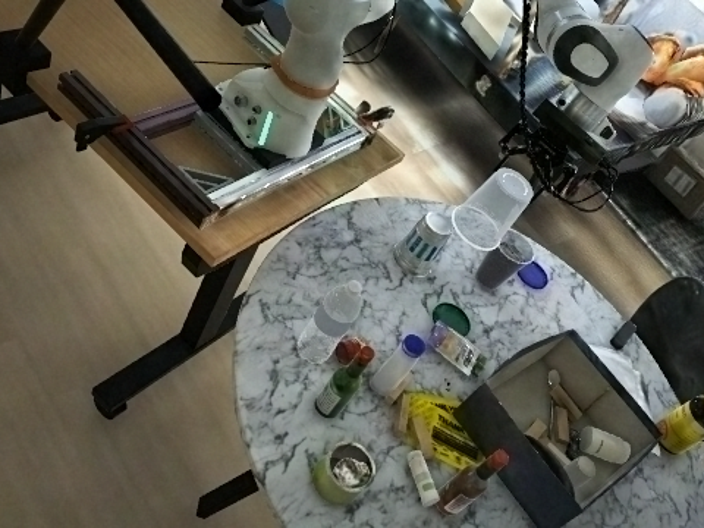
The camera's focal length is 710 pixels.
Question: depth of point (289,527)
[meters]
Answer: 1.07m

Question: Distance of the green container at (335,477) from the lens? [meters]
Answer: 1.09m

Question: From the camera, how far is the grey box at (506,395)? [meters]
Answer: 1.41m

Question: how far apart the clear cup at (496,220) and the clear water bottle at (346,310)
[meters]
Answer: 0.38m

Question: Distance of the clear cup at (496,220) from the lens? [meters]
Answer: 1.36m

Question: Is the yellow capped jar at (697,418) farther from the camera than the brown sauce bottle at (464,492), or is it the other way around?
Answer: the yellow capped jar

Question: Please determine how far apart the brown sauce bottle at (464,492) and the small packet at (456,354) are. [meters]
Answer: 0.33m

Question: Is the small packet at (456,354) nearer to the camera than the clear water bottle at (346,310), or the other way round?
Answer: the clear water bottle

